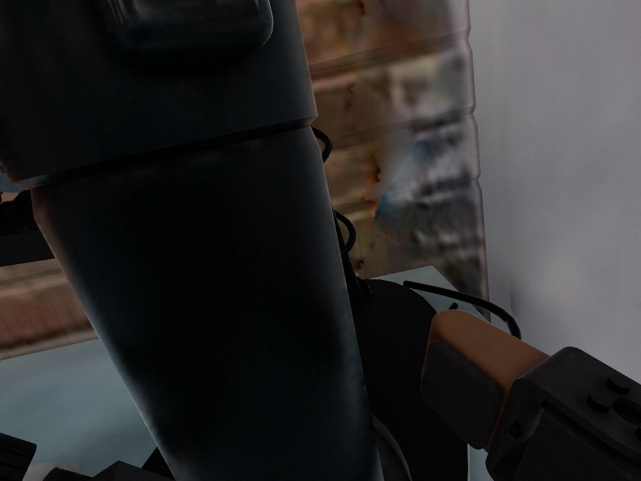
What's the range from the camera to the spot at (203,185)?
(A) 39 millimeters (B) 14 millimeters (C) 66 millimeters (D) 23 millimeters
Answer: C
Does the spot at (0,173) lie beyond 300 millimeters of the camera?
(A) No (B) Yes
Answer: A
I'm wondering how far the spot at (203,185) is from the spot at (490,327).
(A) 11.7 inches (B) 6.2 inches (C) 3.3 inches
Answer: C
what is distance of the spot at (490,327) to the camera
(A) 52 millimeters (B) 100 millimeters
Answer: B
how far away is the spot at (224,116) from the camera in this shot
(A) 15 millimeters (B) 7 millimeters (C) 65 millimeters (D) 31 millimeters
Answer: C
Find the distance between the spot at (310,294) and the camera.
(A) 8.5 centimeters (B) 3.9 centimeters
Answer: A
